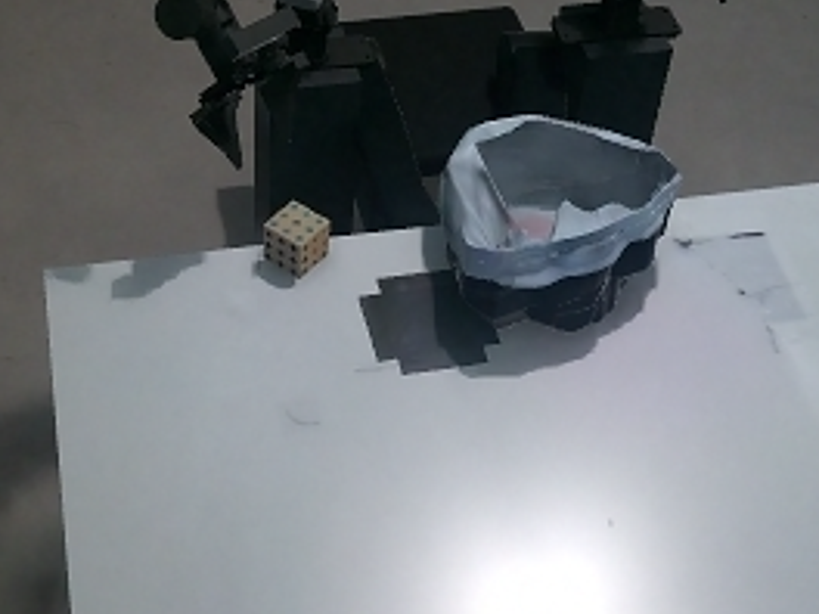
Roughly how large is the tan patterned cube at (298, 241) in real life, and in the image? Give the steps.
Actual size ≈ 8.7 cm
Edge pixels: (266, 222), (325, 257)
Size in pixels = √((325 − 266)² + (257 − 222)²) = 69 px
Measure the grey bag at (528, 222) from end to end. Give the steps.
Actual size ≈ 25.9 cm
Edge pixels: (441, 201), (654, 254)
Size in pixels = √((654 − 441)² + (254 − 201)²) = 219 px
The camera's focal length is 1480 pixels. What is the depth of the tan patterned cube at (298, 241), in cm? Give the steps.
Distance from the camera = focal length × actual size ÷ size in pixels = 1480 × 8.7 ÷ 69 = 186.6 cm
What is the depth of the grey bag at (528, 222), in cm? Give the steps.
Distance from the camera = focal length × actual size ÷ size in pixels = 1480 × 25.9 ÷ 219 = 175.0 cm
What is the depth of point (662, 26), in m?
2.352
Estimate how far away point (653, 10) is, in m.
2.382
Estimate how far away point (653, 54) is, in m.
2.318
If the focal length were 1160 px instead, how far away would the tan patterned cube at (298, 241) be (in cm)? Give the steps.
Distance from the camera = focal length × actual size ÷ size in pixels = 1160 × 8.7 ÷ 69 = 146.3 cm
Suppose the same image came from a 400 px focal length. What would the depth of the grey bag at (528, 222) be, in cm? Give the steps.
Distance from the camera = focal length × actual size ÷ size in pixels = 400 × 25.9 ÷ 219 = 47.3 cm
